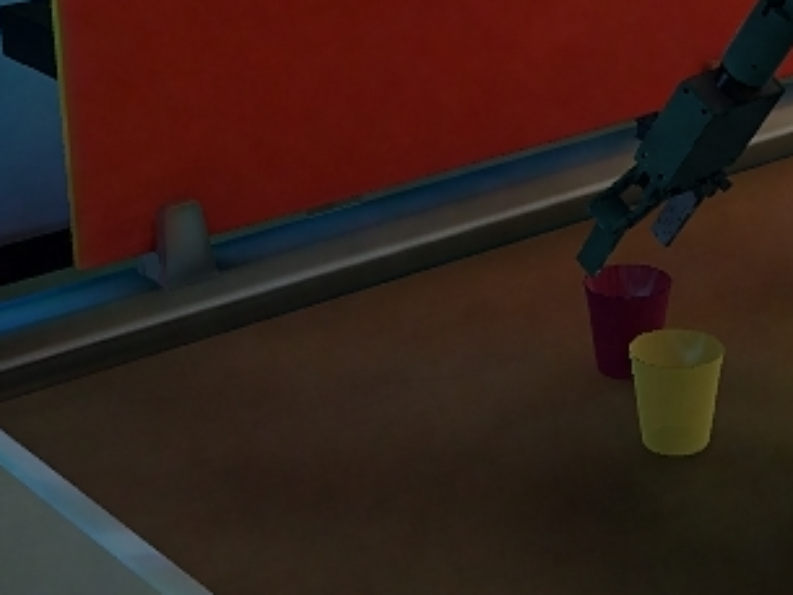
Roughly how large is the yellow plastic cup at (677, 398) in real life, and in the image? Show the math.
Actual span ≈ 10.6 cm
Edge pixels: (677, 327), (677, 454)
Span in the image = 454 − 327 = 127 px
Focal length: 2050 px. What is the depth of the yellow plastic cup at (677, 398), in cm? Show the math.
Depth = focal length × actual span ÷ span in the image = 2050 × 10.6 ÷ 127 = 171.1 cm
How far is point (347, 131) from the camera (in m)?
1.979
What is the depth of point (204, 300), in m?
1.880
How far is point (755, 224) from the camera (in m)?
2.137
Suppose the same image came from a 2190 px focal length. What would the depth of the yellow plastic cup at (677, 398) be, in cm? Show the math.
Depth = focal length × actual span ÷ span in the image = 2190 × 10.6 ÷ 127 = 182.8 cm
